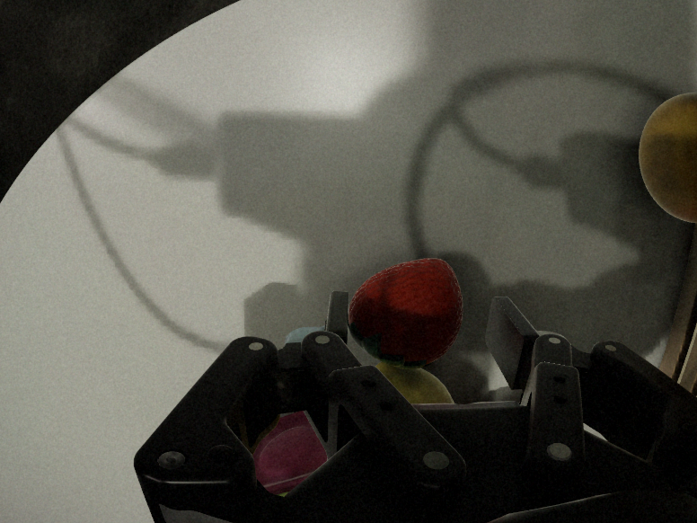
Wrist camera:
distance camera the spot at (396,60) 164 millimeters
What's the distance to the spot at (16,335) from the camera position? 202 millimeters
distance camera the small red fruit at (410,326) 155 millimeters
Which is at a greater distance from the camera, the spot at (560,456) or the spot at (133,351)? The spot at (133,351)
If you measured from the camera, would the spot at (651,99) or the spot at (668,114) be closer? The spot at (668,114)
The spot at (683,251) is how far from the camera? 194 millimeters
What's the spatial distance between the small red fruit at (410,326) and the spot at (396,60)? 107 millimeters
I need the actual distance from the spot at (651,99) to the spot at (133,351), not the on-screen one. 296 millimeters
